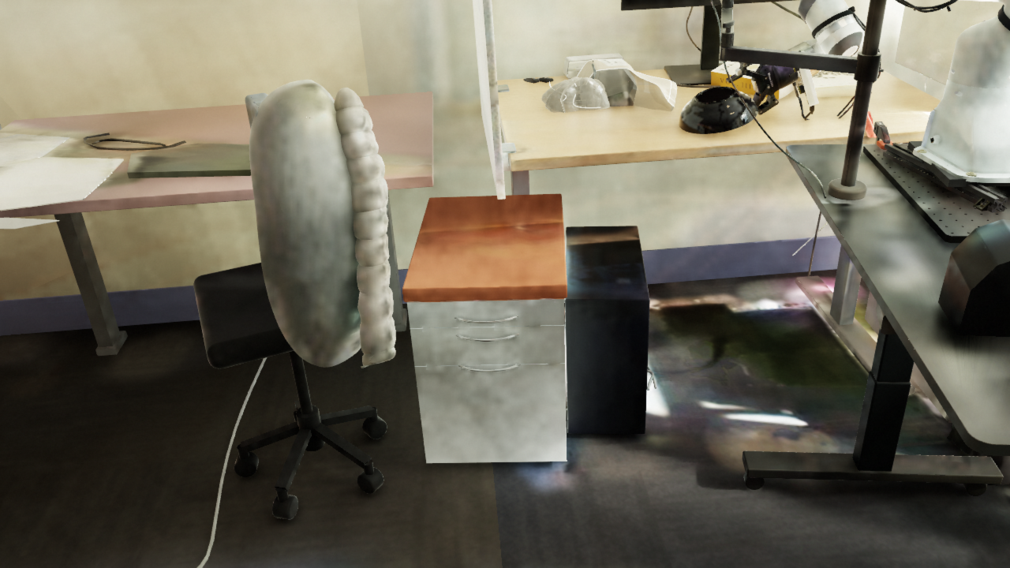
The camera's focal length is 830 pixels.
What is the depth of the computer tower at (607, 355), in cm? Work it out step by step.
Actual span ~ 60.7 cm
Endpoints: (607, 226), (607, 433)
Span in pixels = 433 - 226 = 207 px
Distance from the camera = focal length * actual span / span in pixels = 830 * 60.7 / 207 = 243.4 cm
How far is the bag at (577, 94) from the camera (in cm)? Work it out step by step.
Actual span ~ 16.1 cm
Endpoints: (546, 108), (600, 85)
Span in pixels = sqrt((600 - 546)**2 + (108 - 85)**2) = 59 px
Distance from the camera = focal length * actual span / span in pixels = 830 * 16.1 / 59 = 226.5 cm
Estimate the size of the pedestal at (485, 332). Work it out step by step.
Actual span ~ 75.6 cm
Endpoints: (483, 195), (488, 462)
Span in pixels = sqrt((488 - 483)**2 + (462 - 195)**2) = 267 px
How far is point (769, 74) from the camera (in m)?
2.09
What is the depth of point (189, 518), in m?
2.13
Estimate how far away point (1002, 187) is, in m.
1.51
